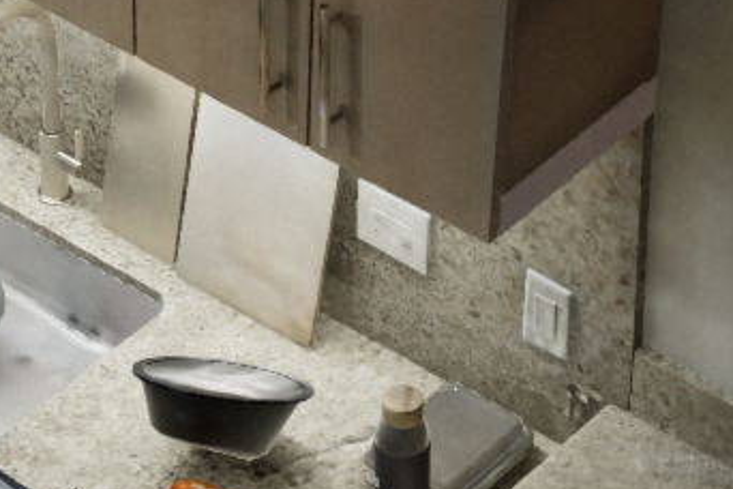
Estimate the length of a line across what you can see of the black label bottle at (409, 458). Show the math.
Actual size ≈ 7.1 cm
Edges: (372, 458), (430, 458)
Apparent size = 430 - 372 = 58 px
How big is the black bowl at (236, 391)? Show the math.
Actual size ≈ 19.2 cm
Edges: (141, 385), (286, 421)
Apparent size = sqrt((286 - 141)^2 + (421 - 385)^2) = 149 px
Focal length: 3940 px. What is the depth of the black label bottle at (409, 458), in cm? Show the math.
Distance from the camera = focal length * actual size / apparent size = 3940 * 7.1 / 58 = 482.3 cm
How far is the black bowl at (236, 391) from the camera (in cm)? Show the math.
Distance from the camera = focal length * actual size / apparent size = 3940 * 19.2 / 149 = 507.7 cm
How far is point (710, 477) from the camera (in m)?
4.872
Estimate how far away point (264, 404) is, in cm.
490.2
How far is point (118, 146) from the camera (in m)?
5.329
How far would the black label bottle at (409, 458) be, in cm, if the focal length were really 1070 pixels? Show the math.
Distance from the camera = focal length * actual size / apparent size = 1070 * 7.1 / 58 = 131.0 cm
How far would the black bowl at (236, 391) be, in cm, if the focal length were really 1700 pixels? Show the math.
Distance from the camera = focal length * actual size / apparent size = 1700 * 19.2 / 149 = 219.1 cm
